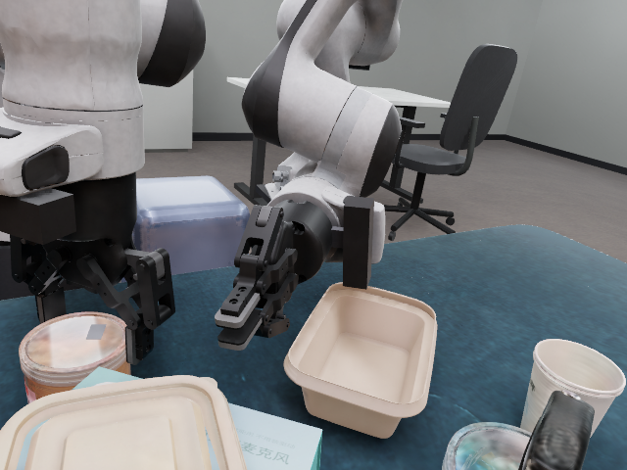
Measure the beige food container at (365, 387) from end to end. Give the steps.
True span ≈ 13.2 cm
Opposite edges: (297, 335), (431, 379)
Span in pixels = √((431 − 297)² + (379 − 335)²) = 141 px
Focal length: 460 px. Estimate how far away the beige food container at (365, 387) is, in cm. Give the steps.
Distance = focal length × true span ÷ span in pixels = 460 × 13.2 ÷ 141 = 43.1 cm
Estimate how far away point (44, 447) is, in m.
0.249
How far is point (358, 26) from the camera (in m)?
0.758
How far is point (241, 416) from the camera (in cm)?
29.4
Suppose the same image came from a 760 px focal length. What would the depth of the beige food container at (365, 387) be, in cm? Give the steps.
Distance = focal length × true span ÷ span in pixels = 760 × 13.2 ÷ 141 = 71.1 cm
